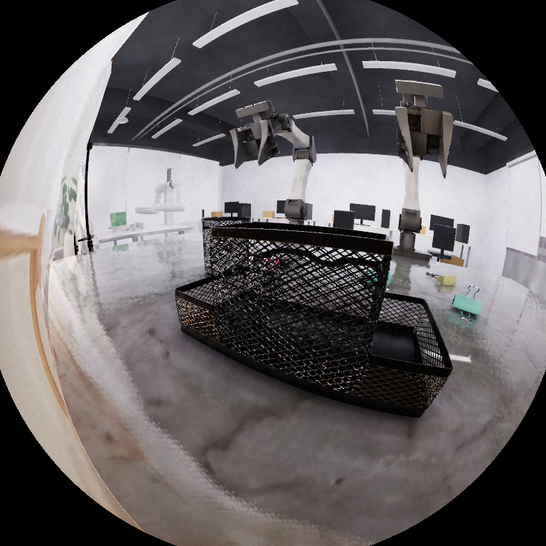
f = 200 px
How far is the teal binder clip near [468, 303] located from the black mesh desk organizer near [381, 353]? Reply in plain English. That's roughly 204 millimeters.
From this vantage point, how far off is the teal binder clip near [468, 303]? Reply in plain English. I'd estimate 190 millimeters.
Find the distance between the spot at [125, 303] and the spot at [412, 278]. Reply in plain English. About 509 millimeters.
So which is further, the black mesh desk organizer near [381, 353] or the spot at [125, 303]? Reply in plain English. The spot at [125, 303] is the farther one.
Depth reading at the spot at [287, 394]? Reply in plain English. Estimated at 109 millimeters.
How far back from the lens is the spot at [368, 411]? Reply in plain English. Depth: 90 millimeters.
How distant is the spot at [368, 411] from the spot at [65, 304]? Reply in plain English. 376 millimeters or so.
